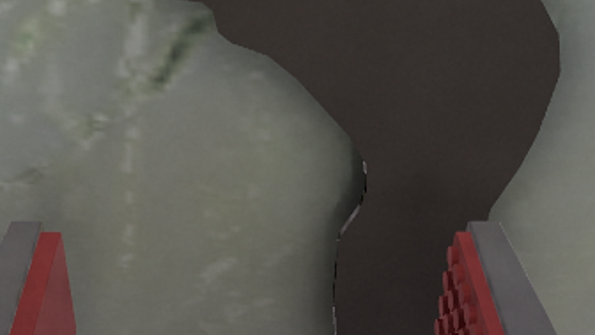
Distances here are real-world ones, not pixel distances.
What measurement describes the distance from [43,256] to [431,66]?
0.069 meters

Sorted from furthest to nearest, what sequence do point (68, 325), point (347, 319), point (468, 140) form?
point (347, 319), point (468, 140), point (68, 325)

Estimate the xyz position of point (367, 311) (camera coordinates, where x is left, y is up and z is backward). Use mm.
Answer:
(-14, -29, -175)

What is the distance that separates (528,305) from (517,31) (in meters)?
0.048

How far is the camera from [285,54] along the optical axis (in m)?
0.142

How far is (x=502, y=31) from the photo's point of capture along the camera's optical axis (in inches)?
5.56

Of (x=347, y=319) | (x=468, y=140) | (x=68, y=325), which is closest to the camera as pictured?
(x=68, y=325)

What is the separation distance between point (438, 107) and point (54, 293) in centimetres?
7.0

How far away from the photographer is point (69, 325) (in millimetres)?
133

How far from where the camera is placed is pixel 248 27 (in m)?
0.140

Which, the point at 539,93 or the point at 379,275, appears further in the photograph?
the point at 379,275

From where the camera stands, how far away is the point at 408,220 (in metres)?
0.161

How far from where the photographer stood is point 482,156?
0.154 m

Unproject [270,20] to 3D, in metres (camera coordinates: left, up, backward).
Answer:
(0.004, 0.024, -0.139)

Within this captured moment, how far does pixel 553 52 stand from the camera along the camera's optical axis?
0.472ft

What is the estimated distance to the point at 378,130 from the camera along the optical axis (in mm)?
149

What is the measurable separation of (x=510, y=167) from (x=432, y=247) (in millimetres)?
22

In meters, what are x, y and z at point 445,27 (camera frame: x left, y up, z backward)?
(-0.024, 0.023, -0.140)

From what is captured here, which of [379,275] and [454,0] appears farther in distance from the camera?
[379,275]

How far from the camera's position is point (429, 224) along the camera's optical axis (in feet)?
0.530

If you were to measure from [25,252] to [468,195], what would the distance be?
80 millimetres
